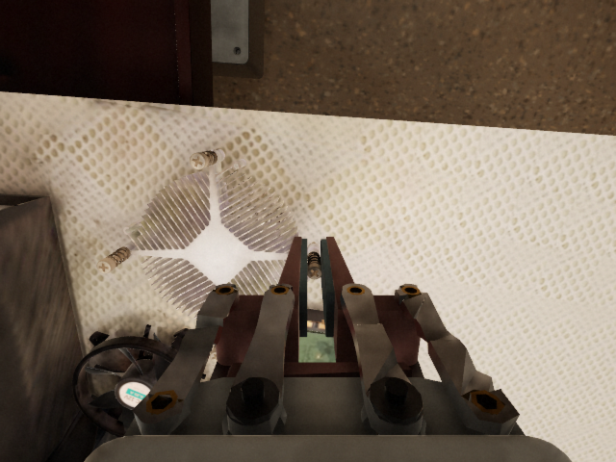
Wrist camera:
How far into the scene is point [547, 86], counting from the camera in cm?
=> 92.1
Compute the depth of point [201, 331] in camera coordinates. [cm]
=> 8.6
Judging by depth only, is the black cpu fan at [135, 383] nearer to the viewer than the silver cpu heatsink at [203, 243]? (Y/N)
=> N.
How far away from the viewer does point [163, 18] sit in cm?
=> 25.1
